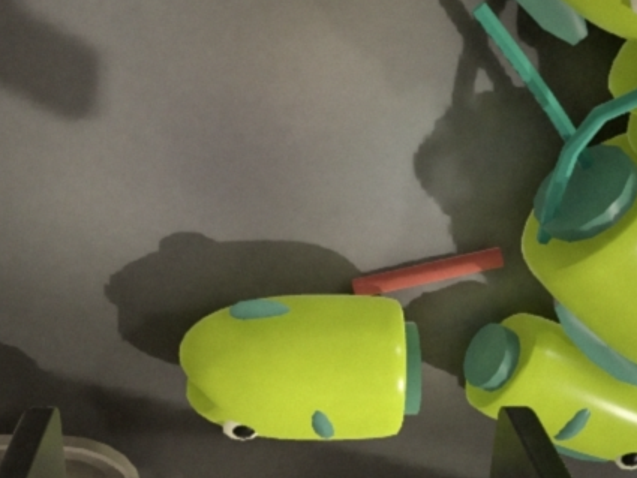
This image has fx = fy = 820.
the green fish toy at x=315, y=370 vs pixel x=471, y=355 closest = The green fish toy at x=315, y=370.
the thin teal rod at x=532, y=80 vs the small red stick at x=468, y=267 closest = The thin teal rod.
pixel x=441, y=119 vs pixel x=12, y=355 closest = Pixel x=441, y=119.
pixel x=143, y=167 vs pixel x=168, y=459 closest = Pixel x=143, y=167.
